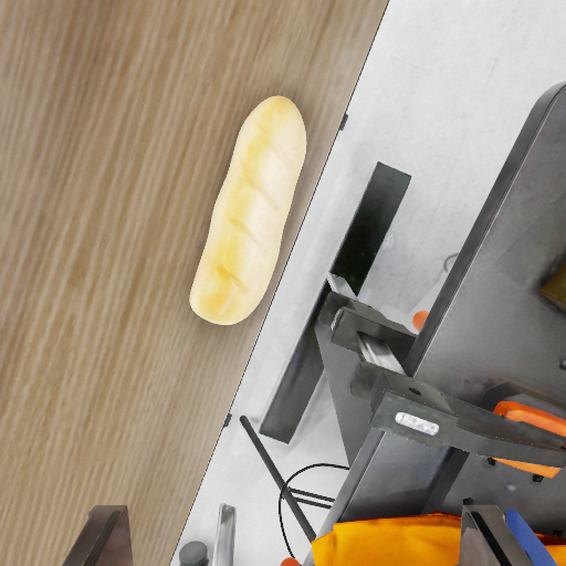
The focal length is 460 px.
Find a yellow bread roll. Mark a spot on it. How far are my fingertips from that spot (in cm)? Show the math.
Where the fingertips would meet: pixel (293, 532), depth ≈ 9.6 cm
Yellow bread roll: pixel (251, 237), depth ≈ 18.7 cm
Forward = object depth − fingertip depth = 18.7 − 9.6 = 9.1 cm
Right of the fingertips ≈ -1.5 cm
Down from the fingertips ≈ -7.1 cm
Straight-line distance = √(forward² + right² + down²) = √(9.1² + (-1.5)² + (-7.1)²) = 11.6 cm
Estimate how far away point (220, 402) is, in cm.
23.2
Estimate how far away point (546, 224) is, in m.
0.21
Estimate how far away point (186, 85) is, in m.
0.20
